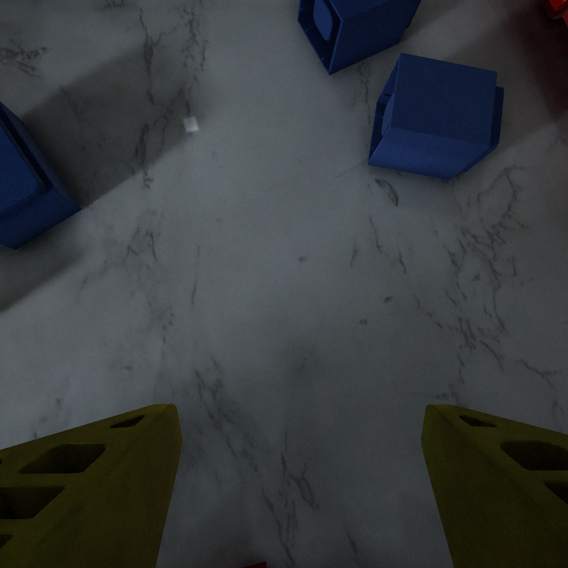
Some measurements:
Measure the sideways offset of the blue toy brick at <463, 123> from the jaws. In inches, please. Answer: 2.4 inches to the right.
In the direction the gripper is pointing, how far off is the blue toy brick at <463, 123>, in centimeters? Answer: ~8.3 centimeters.
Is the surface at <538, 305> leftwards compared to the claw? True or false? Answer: False.
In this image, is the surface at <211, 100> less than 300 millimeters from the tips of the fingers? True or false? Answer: True.
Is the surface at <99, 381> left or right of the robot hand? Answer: Left.
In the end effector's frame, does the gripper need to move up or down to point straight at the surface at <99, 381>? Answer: Down.
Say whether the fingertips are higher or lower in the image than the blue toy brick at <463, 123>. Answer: Lower.
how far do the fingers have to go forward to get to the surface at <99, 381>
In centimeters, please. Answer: ~4.8 centimeters.
